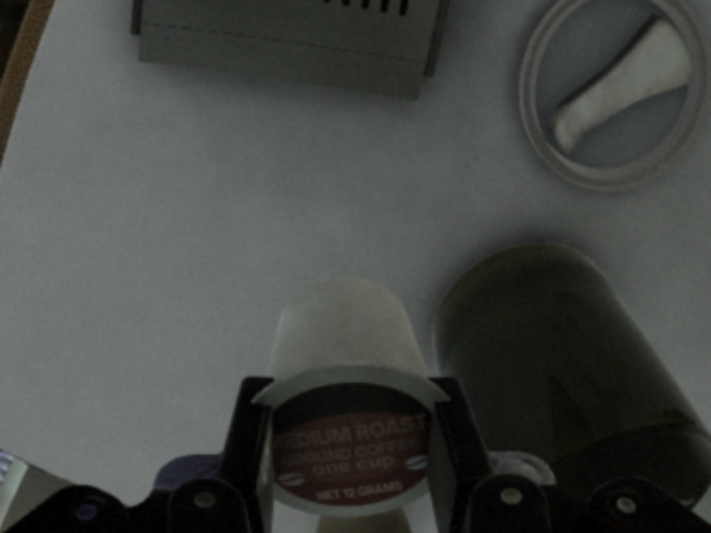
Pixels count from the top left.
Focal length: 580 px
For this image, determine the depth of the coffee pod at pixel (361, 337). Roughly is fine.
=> about 13 cm
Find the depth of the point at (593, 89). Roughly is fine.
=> about 21 cm
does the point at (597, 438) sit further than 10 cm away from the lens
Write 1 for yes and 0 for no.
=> 1
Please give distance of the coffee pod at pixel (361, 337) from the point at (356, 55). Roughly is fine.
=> about 10 cm
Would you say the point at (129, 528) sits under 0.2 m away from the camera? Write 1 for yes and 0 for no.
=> 1
